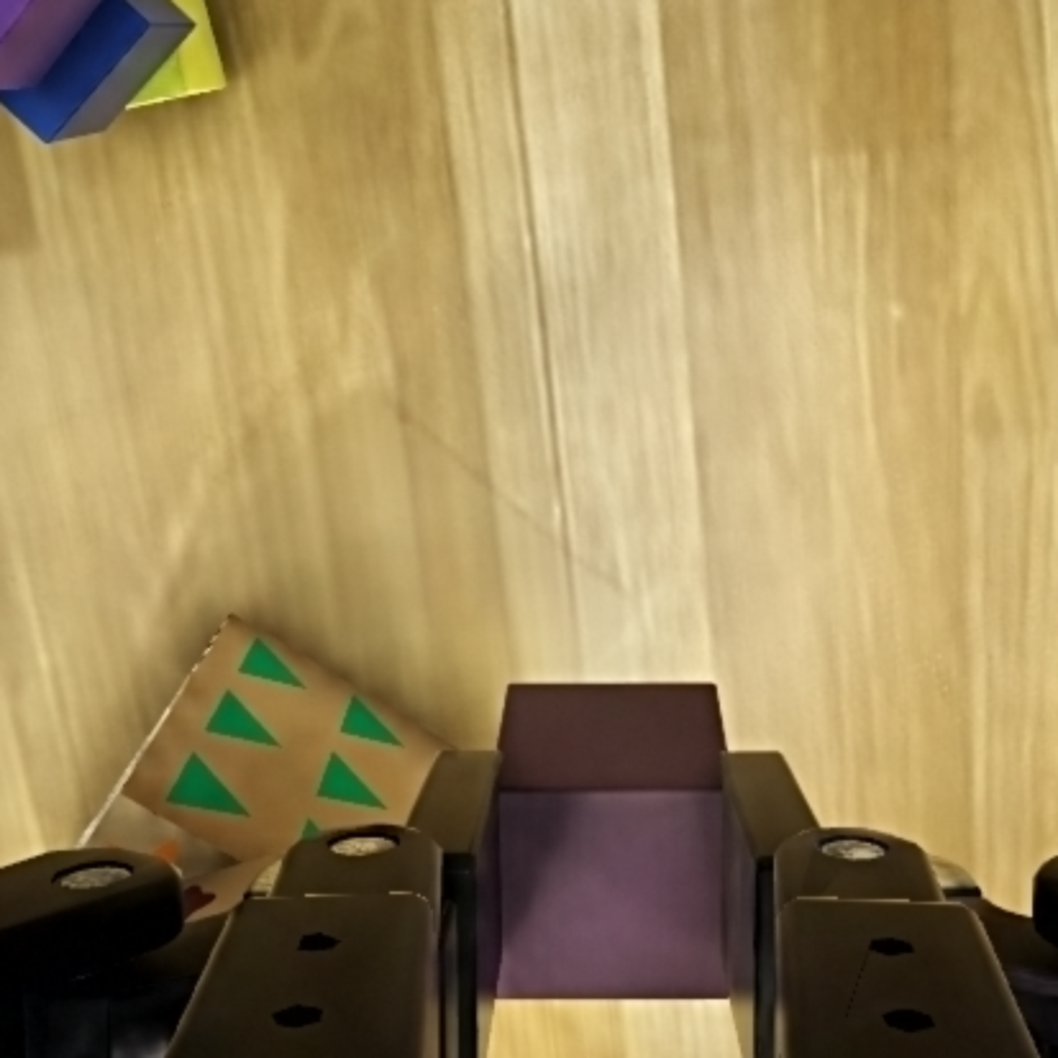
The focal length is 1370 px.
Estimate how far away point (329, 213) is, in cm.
26.0
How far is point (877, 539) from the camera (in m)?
0.28
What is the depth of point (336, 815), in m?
0.24
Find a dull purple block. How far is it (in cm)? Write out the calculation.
Location: (593, 887)
Opposite edges: (613, 684), (613, 998)
Size in the image = 998 - 684 = 314 px
Physical size ≈ 3.4 cm
Depth = focal length * physical size / size in the image = 1370 * 3.4 / 314 = 14.8 cm
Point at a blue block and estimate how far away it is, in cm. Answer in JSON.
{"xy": [80, 83], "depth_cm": 20.3}
